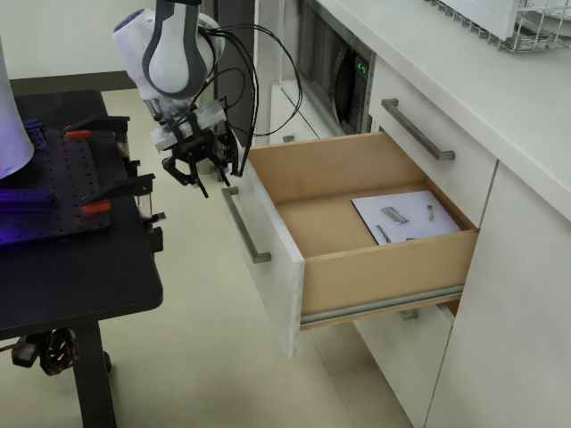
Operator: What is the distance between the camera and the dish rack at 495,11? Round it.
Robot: around 121 cm
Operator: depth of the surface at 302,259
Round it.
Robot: around 102 cm
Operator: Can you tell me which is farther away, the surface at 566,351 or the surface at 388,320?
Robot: the surface at 388,320
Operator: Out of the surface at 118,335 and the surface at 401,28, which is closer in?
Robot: the surface at 401,28
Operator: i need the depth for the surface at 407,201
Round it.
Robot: around 149 cm
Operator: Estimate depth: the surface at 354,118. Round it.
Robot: around 168 cm
